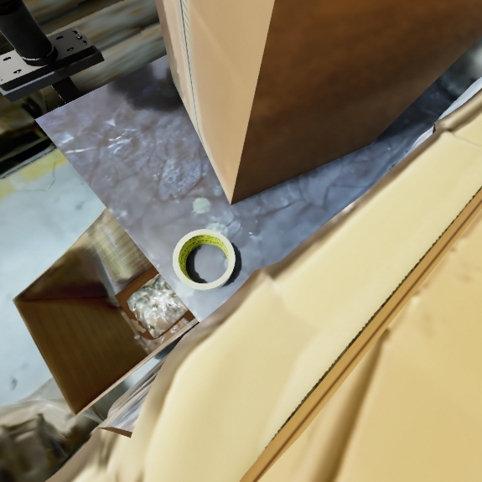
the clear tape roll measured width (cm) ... 9.3
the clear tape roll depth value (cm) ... 24.4
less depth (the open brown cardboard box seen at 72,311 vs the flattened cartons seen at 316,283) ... flattened cartons
